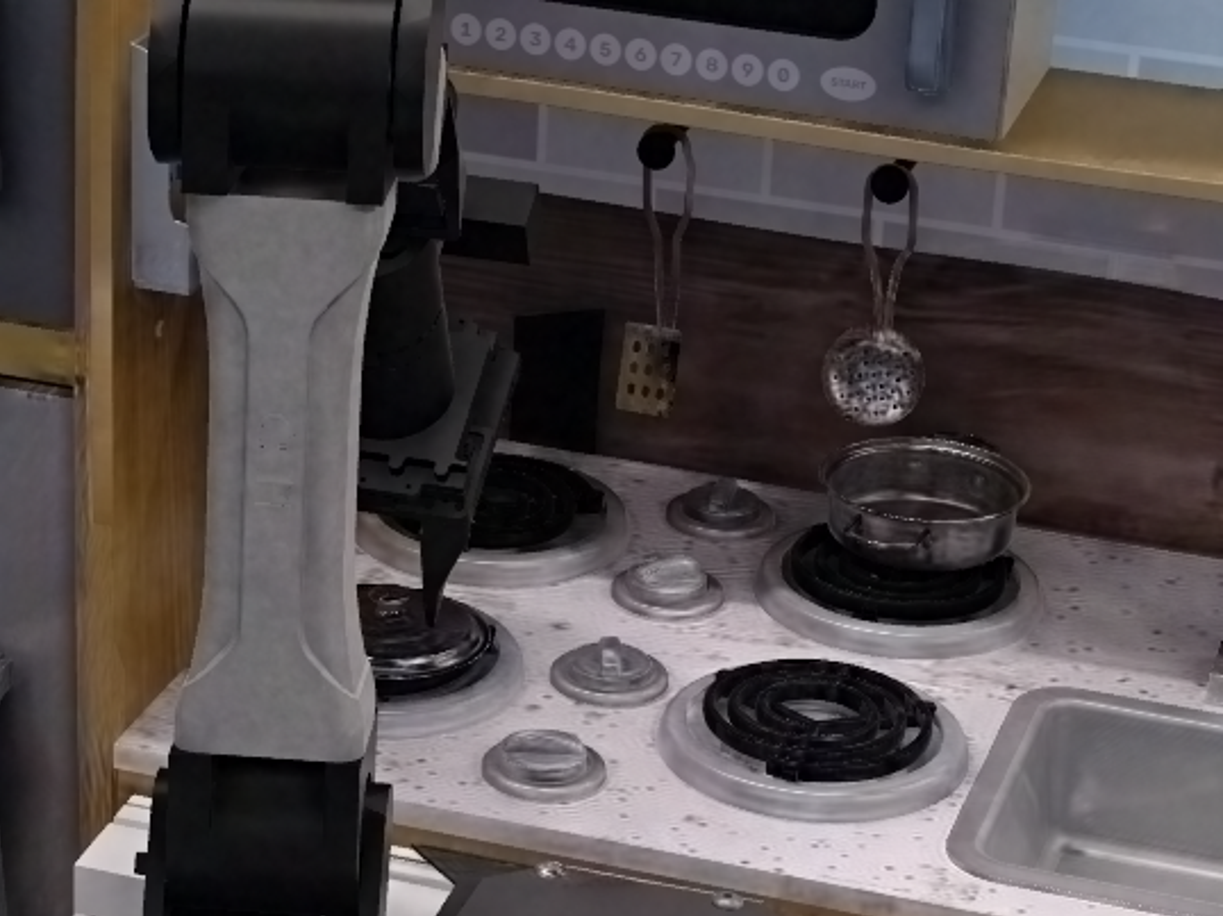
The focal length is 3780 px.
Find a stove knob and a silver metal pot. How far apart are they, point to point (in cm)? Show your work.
Stove knob: pixel (537, 764), depth ≈ 159.4 cm
Silver metal pot: pixel (914, 501), depth ≈ 183.1 cm
Gap in the image plane ≈ 22.4 cm
Depth gap = 183.1 − 159.4 = 23.7 cm
Straight-line distance = √(gap in the image plane² + depth gap²) = √(22.4² + 23.7²) = 32.6 cm
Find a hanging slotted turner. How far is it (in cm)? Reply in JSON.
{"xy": [644, 405], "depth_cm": 183.9}
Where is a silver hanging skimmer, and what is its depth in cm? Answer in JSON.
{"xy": [905, 403], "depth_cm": 178.9}
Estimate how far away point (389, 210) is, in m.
1.247
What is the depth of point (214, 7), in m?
1.212
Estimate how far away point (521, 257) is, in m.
1.638
